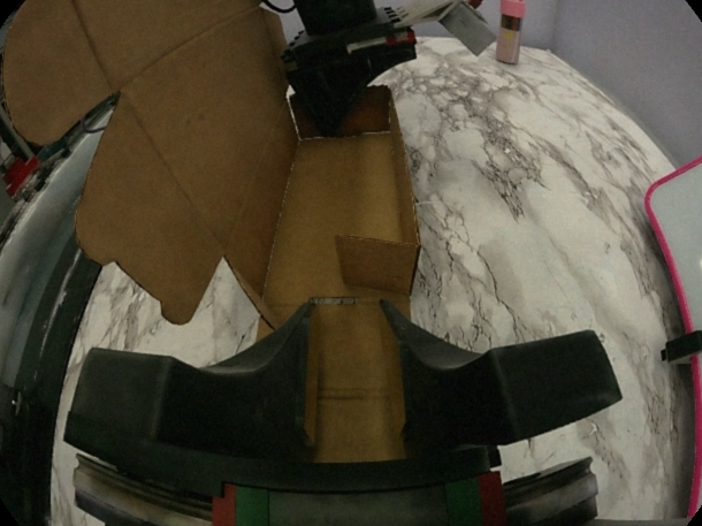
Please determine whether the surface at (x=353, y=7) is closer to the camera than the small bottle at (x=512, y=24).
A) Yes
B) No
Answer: A) Yes
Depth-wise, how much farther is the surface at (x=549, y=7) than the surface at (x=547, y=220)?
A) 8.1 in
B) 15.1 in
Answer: A) 8.1 in
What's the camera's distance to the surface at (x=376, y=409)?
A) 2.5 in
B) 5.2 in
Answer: B) 5.2 in
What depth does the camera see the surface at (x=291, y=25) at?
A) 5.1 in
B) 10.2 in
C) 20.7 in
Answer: C) 20.7 in
